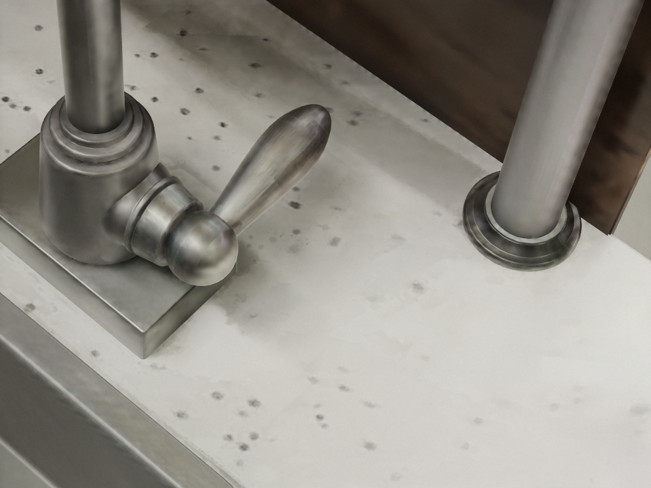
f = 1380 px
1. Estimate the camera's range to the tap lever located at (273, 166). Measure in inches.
18.5
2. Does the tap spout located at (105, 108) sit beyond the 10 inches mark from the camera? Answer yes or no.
Yes
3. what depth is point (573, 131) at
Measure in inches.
18.4
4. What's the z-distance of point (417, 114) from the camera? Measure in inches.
22.1
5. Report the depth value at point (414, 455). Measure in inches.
18.8
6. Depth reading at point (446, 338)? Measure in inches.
19.9
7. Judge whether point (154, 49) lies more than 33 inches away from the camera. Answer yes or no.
No
